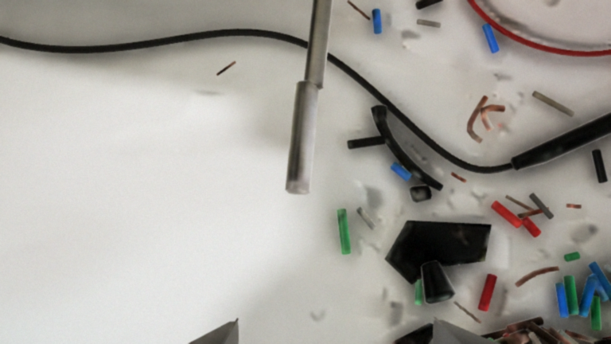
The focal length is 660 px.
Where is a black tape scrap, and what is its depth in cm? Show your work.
Position in the image: (447, 243)
Edge pixels: (435, 304), (438, 222)
Size in pixels = √((438 − 435)² + (304 − 222)²) = 82 px
Real size ≈ 3.6 cm
Depth = focal length × real size ÷ size in pixels = 660 × 3.6 ÷ 82 = 29.0 cm
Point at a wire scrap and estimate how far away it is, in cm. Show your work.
Position in the image: (561, 299)
Edge pixels: (558, 282), (564, 317)
Size in pixels = √((564 − 558)² + (317 − 282)²) = 36 px
Real size ≈ 1.5 cm
Depth = focal length × real size ÷ size in pixels = 660 × 1.5 ÷ 36 = 27.5 cm
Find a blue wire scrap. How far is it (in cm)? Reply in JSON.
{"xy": [595, 282], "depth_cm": 28.1}
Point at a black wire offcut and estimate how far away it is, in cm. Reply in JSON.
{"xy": [426, 178], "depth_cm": 28.8}
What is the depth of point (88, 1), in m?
0.300
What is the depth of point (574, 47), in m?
0.316
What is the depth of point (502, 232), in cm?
29.1
